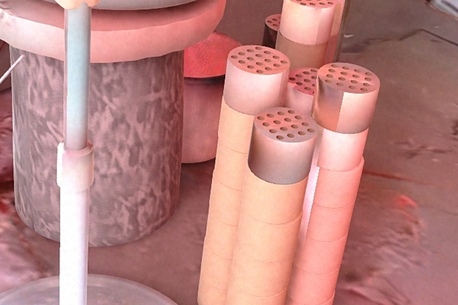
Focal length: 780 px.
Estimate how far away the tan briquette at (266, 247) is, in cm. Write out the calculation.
Actual size ≈ 9.9 cm
Opposite edges: (235, 243), (294, 252)
Apparent size = √((294 - 235)² + (252 - 243)²) = 60 px
Depth = focal length · actual size / apparent size = 780 · 9.9 / 60 = 128.7 cm
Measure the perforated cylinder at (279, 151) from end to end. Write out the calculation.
Actual size ≈ 12.3 cm
Opposite edges: (274, 183), (288, 108)
Apparent size = √((288 - 274)² + (183 - 108)²) = 76 px
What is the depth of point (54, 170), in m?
1.46
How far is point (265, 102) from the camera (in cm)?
122.1
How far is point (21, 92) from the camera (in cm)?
143.0
